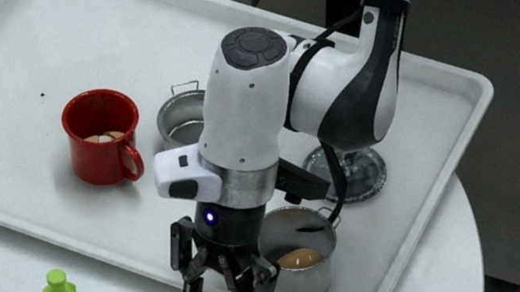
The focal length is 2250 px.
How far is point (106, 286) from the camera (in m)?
2.593
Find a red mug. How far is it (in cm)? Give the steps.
Pixel: (118, 154)
Endpoints: (95, 89), (111, 185)
Span in the image = √((111 − 95)² + (185 − 89)²) = 97 px
Actual span ≈ 11.6 cm
Depth = focal length × actual span ÷ span in the image = 2250 × 11.6 ÷ 97 = 269.1 cm
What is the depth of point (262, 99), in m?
2.315
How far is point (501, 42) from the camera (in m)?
3.848
